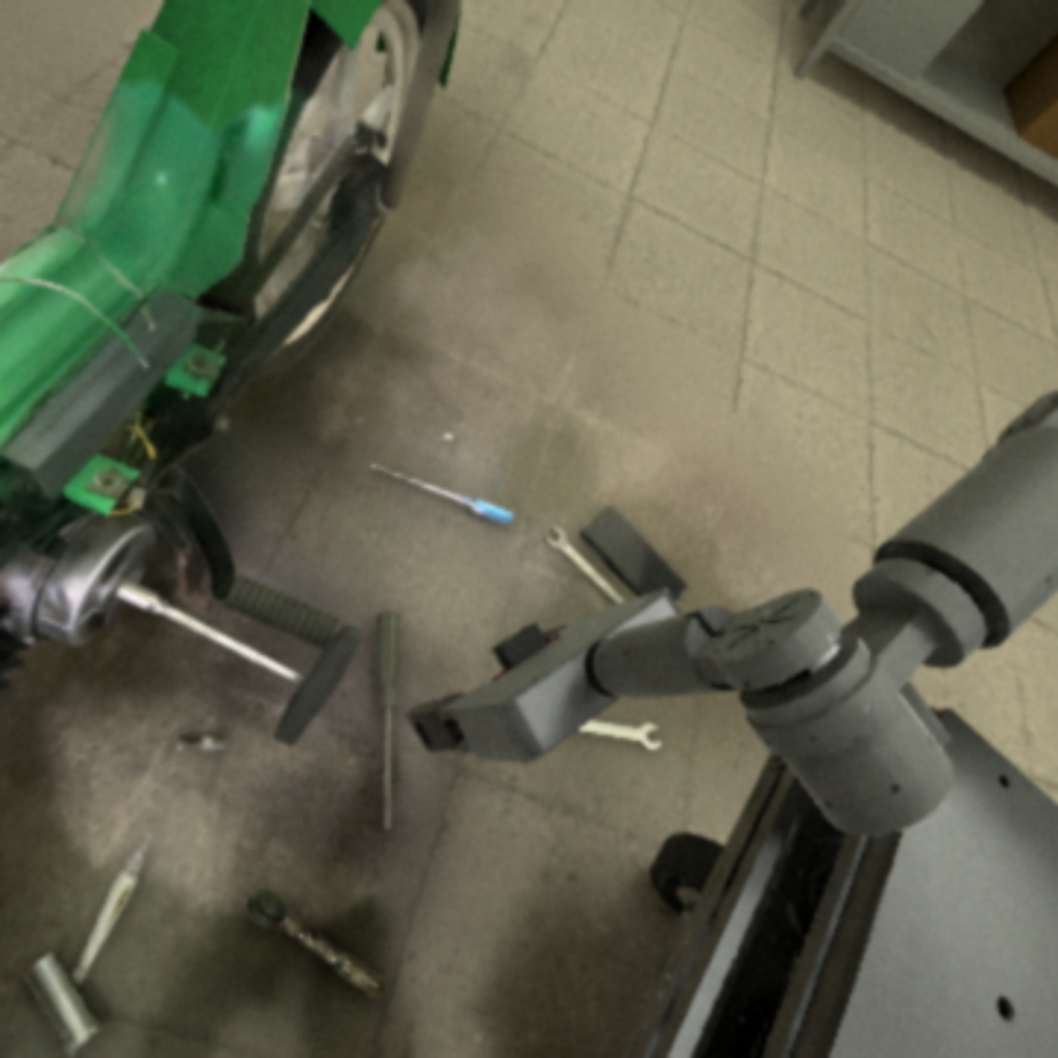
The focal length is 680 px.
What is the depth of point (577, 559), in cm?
95.0
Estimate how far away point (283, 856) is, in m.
0.685
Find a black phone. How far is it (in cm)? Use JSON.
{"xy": [618, 533], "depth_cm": 98.9}
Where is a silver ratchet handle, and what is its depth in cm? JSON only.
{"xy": [271, 909], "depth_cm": 64.2}
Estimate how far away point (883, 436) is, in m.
1.314
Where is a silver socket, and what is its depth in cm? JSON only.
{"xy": [54, 1003], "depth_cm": 56.5}
